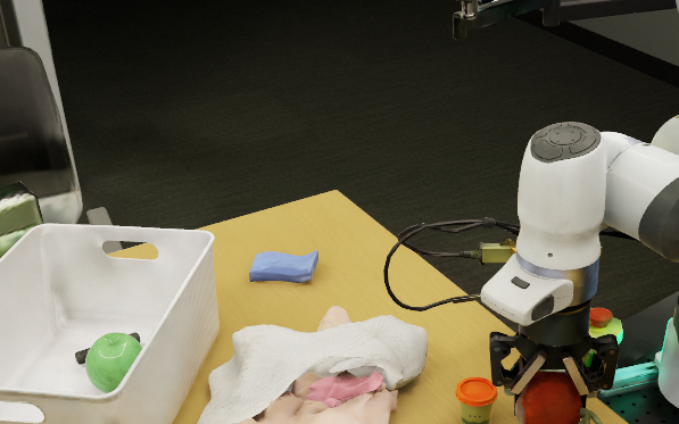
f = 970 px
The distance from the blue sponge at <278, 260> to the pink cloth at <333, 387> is 1.3 ft.
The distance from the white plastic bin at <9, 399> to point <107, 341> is 0.7 ft.
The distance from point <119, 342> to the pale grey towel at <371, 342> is 1.1 ft.
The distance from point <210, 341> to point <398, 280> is 1.1 ft.
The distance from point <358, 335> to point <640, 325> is 1.9 ft.
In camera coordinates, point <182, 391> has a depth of 4.3 ft.
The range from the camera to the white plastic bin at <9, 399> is 3.6 ft.
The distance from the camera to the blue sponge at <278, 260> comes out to 5.2 ft.
